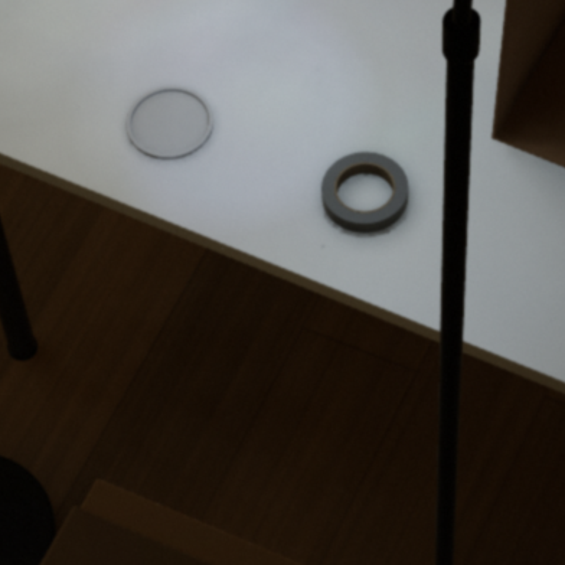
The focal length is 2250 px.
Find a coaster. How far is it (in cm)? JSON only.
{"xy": [170, 124], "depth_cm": 255.5}
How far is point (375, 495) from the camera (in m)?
3.105
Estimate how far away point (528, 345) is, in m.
2.363
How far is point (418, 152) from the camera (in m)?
2.505
